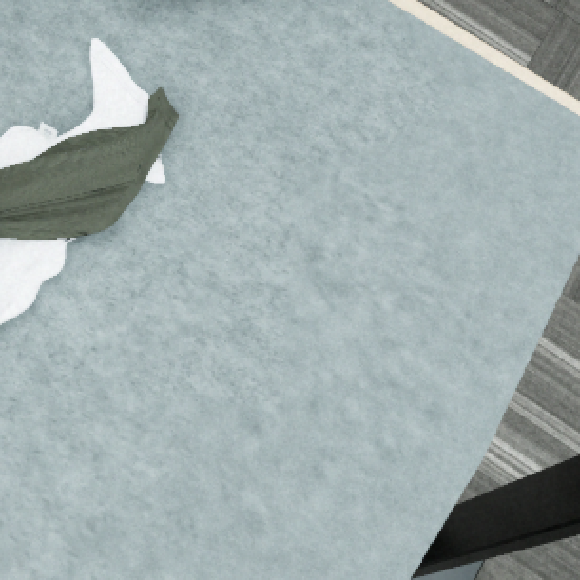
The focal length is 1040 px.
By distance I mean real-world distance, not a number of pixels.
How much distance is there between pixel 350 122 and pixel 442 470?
0.892 ft

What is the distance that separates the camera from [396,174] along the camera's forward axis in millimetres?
802

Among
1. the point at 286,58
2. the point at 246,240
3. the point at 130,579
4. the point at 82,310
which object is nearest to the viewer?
the point at 130,579

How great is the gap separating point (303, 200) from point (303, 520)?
232 mm

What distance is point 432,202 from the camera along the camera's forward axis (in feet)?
2.629

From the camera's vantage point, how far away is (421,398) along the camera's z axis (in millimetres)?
743

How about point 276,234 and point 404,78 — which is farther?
point 404,78

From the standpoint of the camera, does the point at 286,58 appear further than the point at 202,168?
Yes

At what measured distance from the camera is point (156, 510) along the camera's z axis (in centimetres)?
67.2

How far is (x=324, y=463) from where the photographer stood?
0.710 m

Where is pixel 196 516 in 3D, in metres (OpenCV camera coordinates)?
(-0.060, 0.146, 0.677)

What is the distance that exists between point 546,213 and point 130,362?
13.68 inches

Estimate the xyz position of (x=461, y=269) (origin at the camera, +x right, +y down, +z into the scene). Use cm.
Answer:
(12.7, -1.6, 78.7)

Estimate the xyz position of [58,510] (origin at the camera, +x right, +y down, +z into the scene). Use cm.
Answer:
(-14.6, 13.9, 65.7)

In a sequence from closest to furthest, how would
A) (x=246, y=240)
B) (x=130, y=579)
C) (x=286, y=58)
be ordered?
(x=130, y=579) → (x=246, y=240) → (x=286, y=58)

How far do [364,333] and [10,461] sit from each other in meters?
0.259

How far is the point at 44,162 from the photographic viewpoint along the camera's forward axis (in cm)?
71.6

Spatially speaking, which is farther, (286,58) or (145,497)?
(286,58)

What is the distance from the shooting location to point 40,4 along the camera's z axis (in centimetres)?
77.9

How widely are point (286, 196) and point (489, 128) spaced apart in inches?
7.26

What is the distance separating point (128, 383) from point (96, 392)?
0.074ft

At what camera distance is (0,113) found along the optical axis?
74.0 centimetres

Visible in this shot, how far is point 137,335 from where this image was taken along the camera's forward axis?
27.89 inches
